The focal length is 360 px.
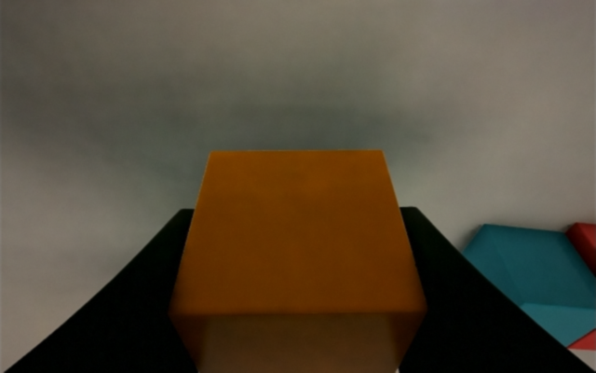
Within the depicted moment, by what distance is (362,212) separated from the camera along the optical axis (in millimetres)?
69

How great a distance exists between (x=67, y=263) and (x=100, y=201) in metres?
0.056

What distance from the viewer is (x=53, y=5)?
9.9cm

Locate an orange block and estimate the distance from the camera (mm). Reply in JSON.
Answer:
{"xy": [257, 283], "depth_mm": 58}

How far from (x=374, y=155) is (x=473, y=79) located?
5.8 centimetres

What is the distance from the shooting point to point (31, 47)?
10.7cm

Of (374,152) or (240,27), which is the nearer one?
(374,152)

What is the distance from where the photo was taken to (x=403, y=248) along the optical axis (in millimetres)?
63

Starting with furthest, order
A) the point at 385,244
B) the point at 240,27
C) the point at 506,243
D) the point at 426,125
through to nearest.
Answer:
the point at 506,243 → the point at 426,125 → the point at 240,27 → the point at 385,244

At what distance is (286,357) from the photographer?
6.6 cm

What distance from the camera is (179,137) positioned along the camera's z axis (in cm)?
13.0

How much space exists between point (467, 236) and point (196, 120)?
13.2 cm

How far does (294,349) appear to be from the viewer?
0.064 metres

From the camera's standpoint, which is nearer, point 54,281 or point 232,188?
point 232,188

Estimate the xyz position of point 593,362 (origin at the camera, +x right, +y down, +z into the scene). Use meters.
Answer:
(0.224, 0.133, 0.272)

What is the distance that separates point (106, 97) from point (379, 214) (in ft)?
0.327

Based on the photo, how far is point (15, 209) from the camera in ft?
0.509

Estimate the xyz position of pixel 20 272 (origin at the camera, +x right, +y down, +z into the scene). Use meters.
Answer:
(-0.146, 0.045, 0.188)
